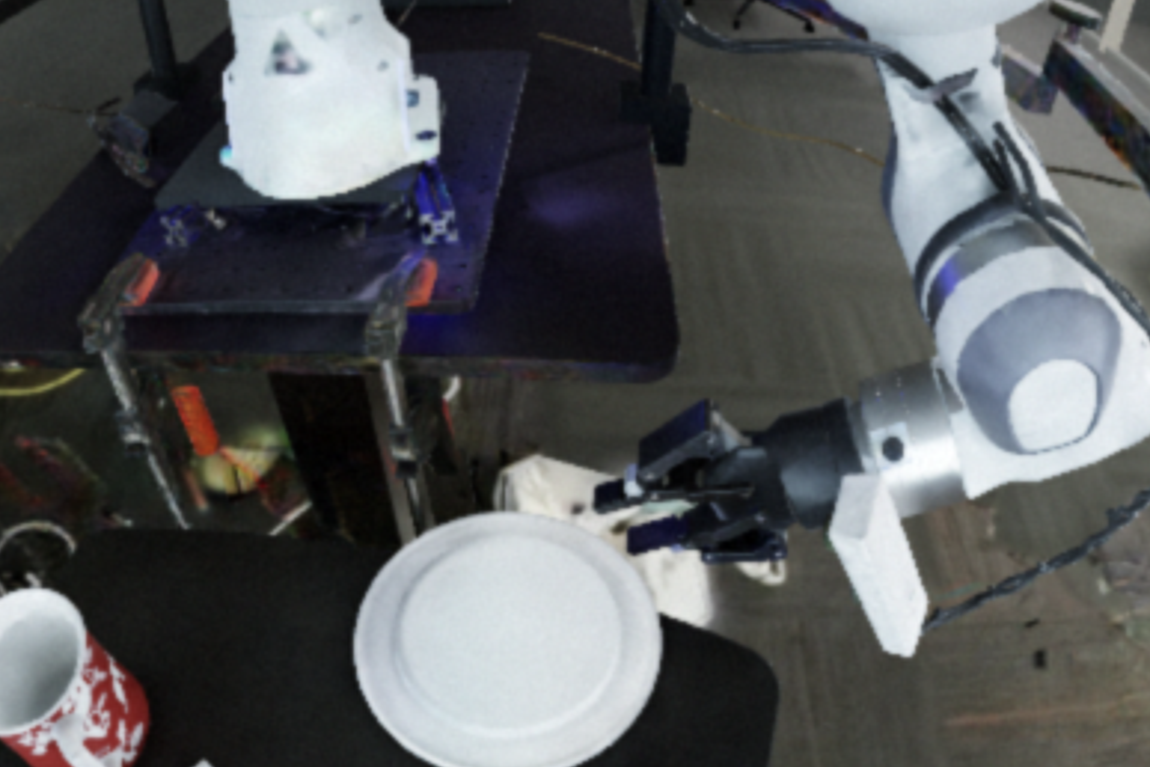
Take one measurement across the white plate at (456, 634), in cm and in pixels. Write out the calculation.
True size ≈ 19.3 cm
Edge pixels: (354, 645), (662, 645)
Apparent size = 662 - 354 = 308 px
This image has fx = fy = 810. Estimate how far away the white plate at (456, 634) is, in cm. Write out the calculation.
Depth = focal length · true size / apparent size = 810 · 19.3 / 308 = 50.8 cm
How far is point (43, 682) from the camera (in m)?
0.426
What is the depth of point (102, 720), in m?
0.382
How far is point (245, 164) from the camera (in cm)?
56.6
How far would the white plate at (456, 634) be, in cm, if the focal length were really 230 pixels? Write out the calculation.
Depth = focal length · true size / apparent size = 230 · 19.3 / 308 = 14.4 cm
